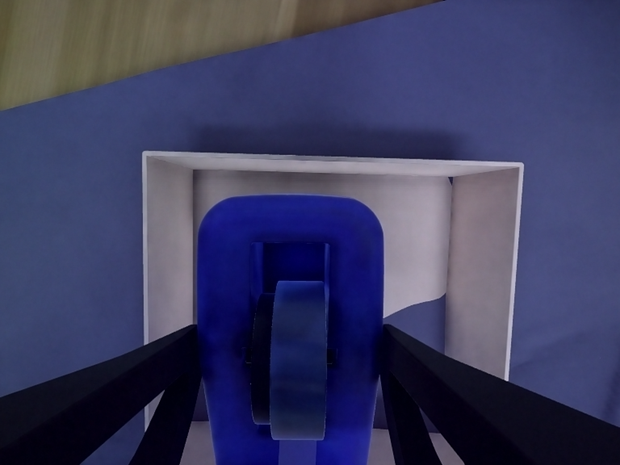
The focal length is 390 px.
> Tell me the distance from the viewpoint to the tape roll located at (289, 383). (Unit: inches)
3.4 in.
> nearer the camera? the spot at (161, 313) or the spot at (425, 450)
The spot at (425, 450).
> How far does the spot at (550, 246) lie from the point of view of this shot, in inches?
8.8 in.
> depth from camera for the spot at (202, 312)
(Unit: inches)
4.1 in.
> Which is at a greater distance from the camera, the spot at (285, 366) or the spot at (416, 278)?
The spot at (416, 278).
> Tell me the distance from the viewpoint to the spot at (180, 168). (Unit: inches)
7.6 in.
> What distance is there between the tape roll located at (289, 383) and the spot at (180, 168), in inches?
5.4 in.
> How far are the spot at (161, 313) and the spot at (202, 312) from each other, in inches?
3.0 in.
